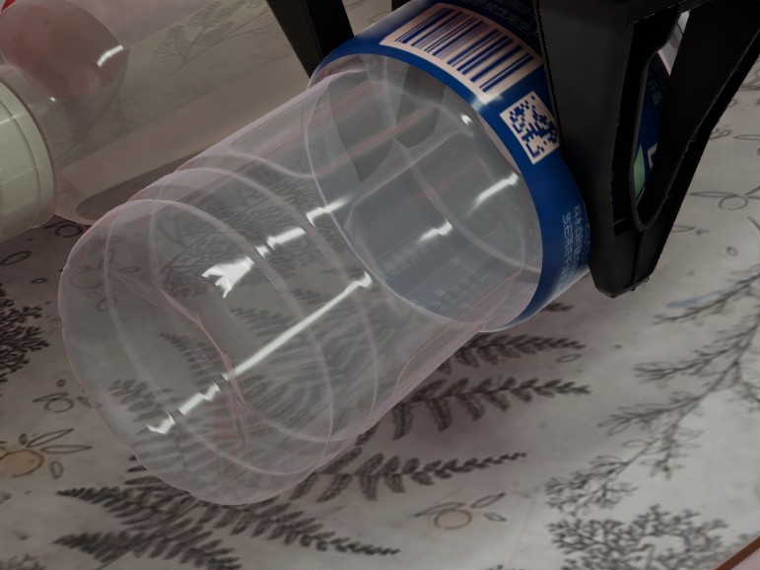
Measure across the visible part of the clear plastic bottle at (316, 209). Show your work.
Physical size ≈ 5.9 cm
Edge pixels: (253, 121), (432, 371)
Size in the image = sqrt((432 - 253)^2 + (371 - 121)^2) = 307 px
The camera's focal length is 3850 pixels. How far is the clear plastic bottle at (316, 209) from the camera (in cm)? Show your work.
Depth = focal length * physical size / size in the image = 3850 * 5.9 / 307 = 74.0 cm
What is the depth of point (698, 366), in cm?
84.3
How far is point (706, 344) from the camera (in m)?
0.851
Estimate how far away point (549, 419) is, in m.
0.829
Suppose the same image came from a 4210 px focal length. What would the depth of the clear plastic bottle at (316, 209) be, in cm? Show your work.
Depth = focal length * physical size / size in the image = 4210 * 5.9 / 307 = 80.9 cm
